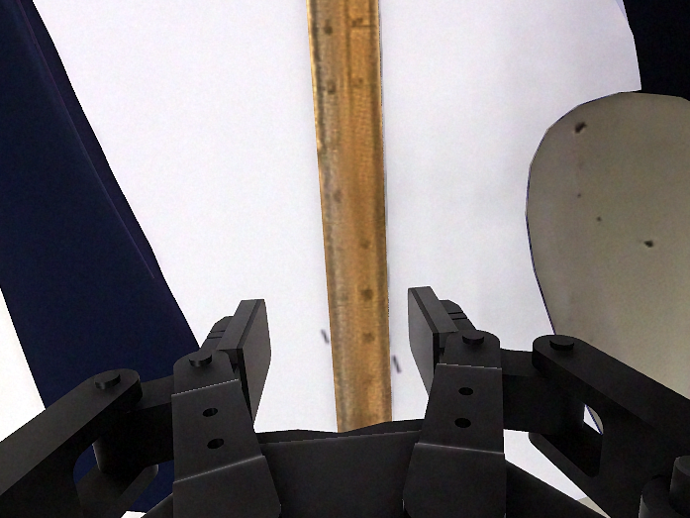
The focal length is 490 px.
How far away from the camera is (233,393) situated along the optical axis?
3.43 inches

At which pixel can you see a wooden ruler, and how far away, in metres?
(349, 241), 0.238 metres

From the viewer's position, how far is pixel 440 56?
8.62 inches

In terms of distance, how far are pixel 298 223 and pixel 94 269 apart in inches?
4.14

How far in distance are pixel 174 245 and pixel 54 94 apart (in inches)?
3.30

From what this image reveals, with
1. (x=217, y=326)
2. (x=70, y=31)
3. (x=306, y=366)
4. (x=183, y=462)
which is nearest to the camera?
(x=183, y=462)

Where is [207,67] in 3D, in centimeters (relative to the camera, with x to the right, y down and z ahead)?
(-6.1, -8.5, 21.9)

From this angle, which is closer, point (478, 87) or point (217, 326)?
point (217, 326)

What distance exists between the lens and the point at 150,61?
0.713 ft

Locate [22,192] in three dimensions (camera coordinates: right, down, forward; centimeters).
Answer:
(-15.3, -3.1, 23.5)

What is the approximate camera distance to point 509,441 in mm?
280

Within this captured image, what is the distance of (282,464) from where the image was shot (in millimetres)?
77

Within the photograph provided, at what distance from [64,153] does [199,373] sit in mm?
175

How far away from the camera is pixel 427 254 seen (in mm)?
246

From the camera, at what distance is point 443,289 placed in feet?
0.826

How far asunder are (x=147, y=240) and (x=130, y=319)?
4.5cm

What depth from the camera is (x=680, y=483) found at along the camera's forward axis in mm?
69

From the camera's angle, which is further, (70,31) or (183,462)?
(70,31)
